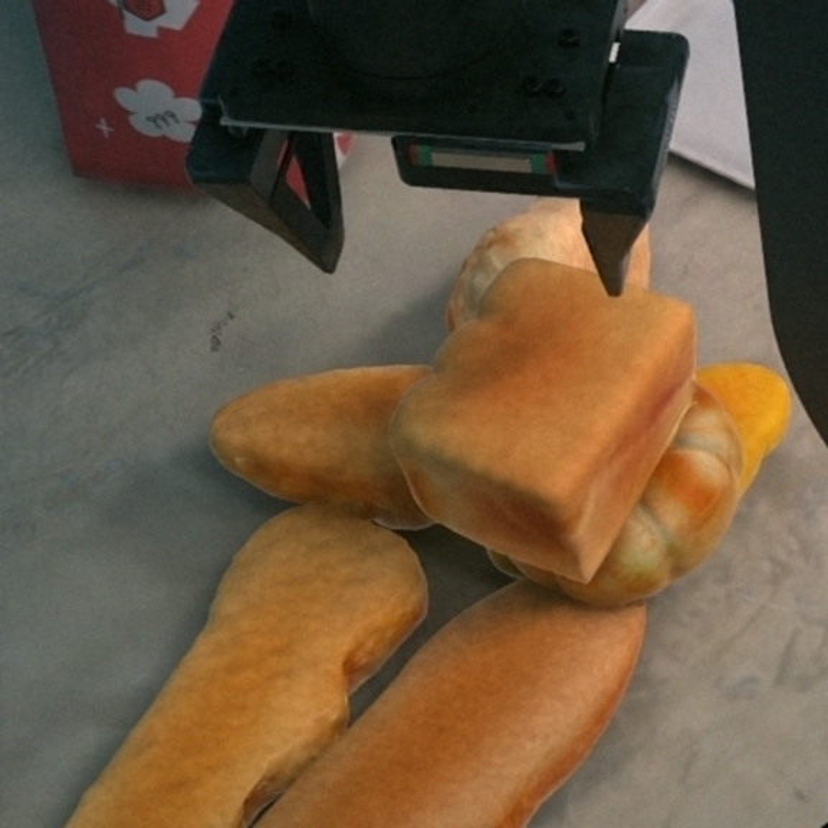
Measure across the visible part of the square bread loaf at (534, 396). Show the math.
Real span ≈ 8.1 cm
Edge pixels: (442, 343), (655, 466)
Apparent span = √((655 - 442)² + (466 - 343)²) = 246 px
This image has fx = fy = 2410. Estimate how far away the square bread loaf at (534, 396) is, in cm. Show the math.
Depth = focal length · real span / apparent span = 2410 · 8.1 / 246 = 79.4 cm
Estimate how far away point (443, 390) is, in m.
0.775
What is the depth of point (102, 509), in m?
0.902
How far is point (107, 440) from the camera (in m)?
0.922
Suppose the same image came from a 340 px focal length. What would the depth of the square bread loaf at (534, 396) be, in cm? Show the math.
Depth = focal length · real span / apparent span = 340 · 8.1 / 246 = 11.2 cm
